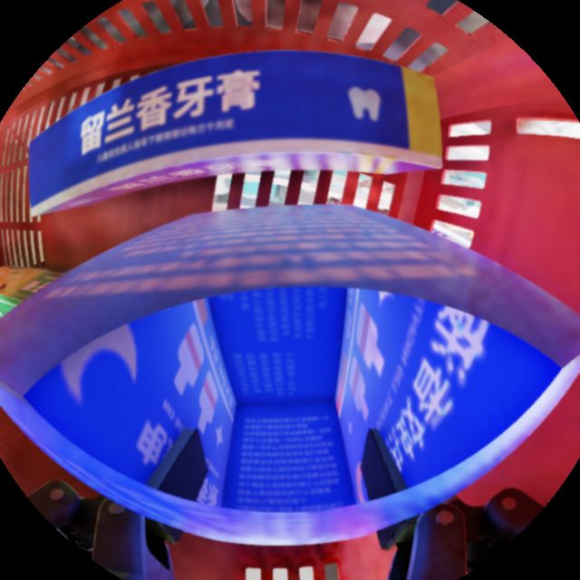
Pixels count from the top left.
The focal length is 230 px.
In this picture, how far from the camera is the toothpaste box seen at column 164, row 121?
Around 0.053 metres.
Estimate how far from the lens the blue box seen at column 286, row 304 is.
Around 0.113 metres.
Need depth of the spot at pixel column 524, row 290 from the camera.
Around 0.015 metres.
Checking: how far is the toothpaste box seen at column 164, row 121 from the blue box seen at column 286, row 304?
Around 0.095 metres.
